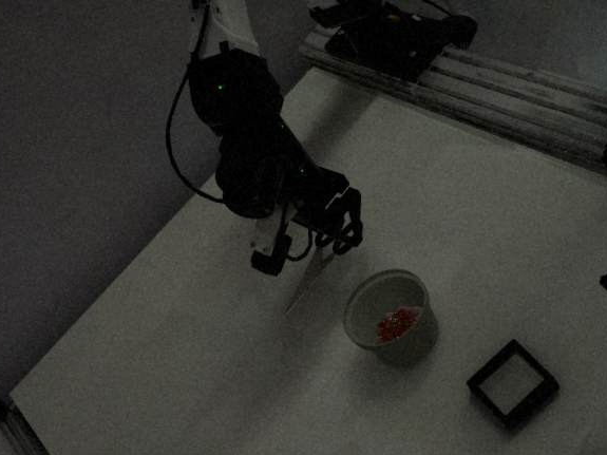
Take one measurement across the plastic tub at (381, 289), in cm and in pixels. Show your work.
True size ≈ 11.2 cm
Edges: (353, 291), (436, 338)
Size in pixels = √((436 - 353)² + (338 - 291)²) = 95 px
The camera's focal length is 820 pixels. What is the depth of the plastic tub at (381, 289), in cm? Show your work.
Distance from the camera = focal length · true size / size in pixels = 820 · 11.2 / 95 = 96.7 cm
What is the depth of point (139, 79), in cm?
124.4
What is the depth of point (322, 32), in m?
1.394
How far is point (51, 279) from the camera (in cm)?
126.6
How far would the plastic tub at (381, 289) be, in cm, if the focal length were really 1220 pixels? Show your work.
Distance from the camera = focal length · true size / size in pixels = 1220 · 11.2 / 95 = 143.8 cm
